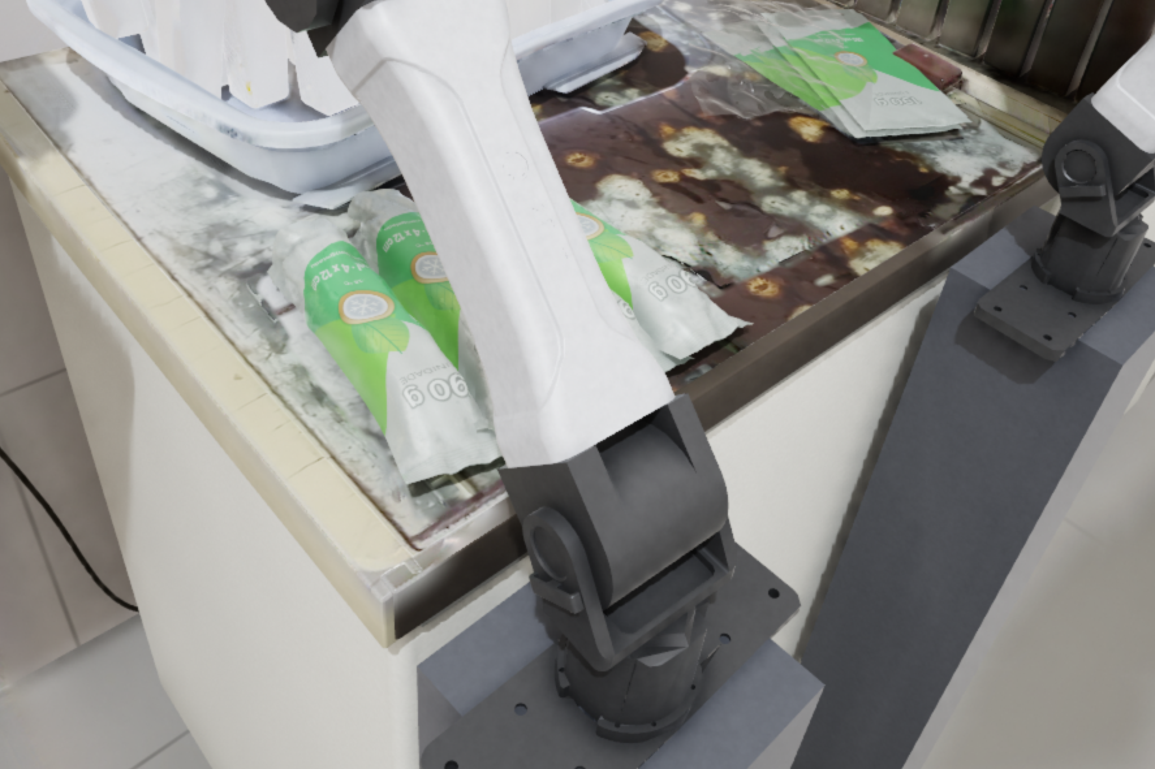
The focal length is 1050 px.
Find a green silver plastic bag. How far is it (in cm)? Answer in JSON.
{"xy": [317, 256], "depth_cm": 65.6}
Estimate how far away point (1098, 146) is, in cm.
72.6
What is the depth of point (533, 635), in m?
0.518
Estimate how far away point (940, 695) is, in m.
1.004
